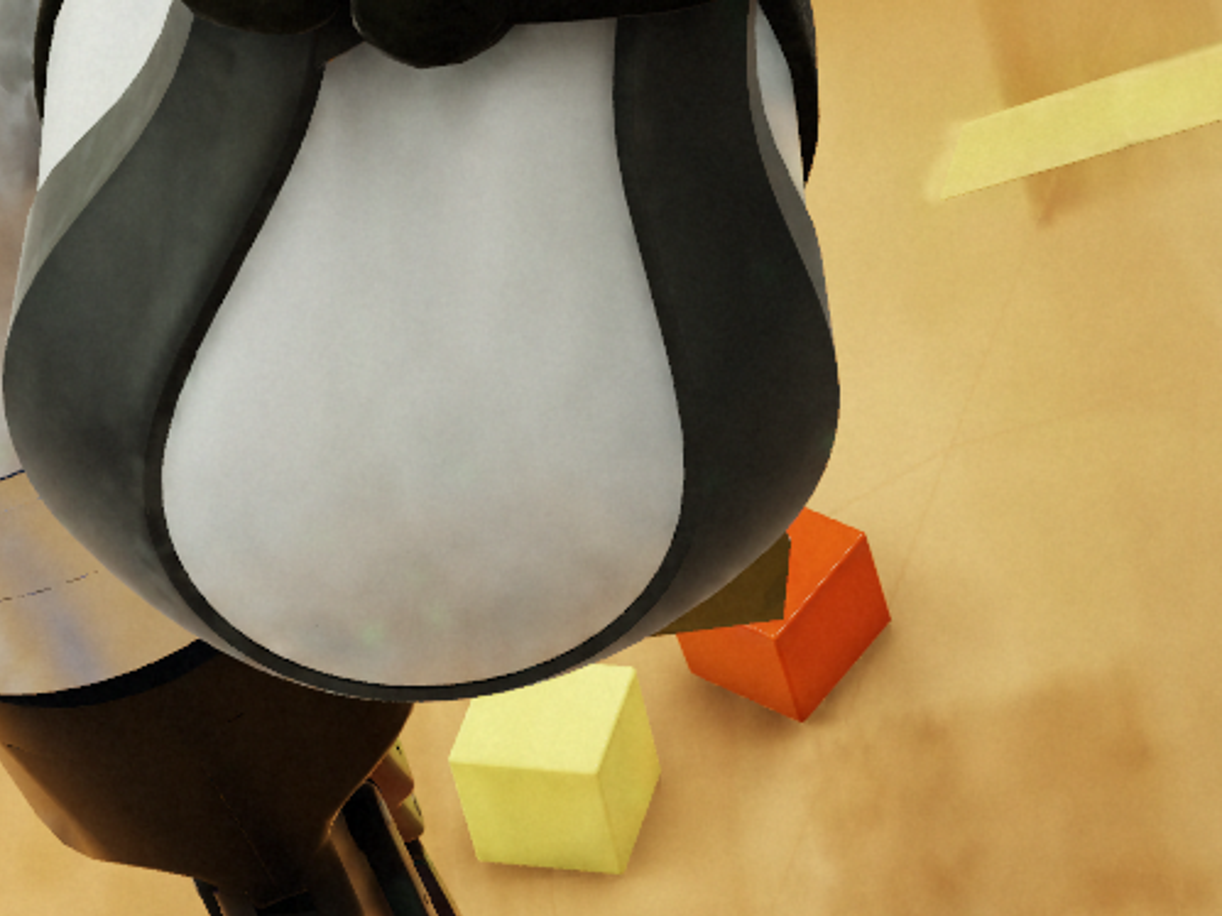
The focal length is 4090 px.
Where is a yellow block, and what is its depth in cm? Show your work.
Pixel: (542, 782)
Opposite edges: (463, 805), (656, 756)
Apparent size = sqrt((656 - 463)^2 + (805 - 756)^2) = 199 px
Real size ≈ 4.2 cm
Distance = focal length * real size / apparent size = 4090 * 4.2 / 199 = 86.3 cm
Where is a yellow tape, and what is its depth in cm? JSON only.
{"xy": [1120, 118], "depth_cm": 94.1}
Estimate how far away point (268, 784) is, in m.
0.654
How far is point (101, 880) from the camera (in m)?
0.895
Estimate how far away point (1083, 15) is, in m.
0.966
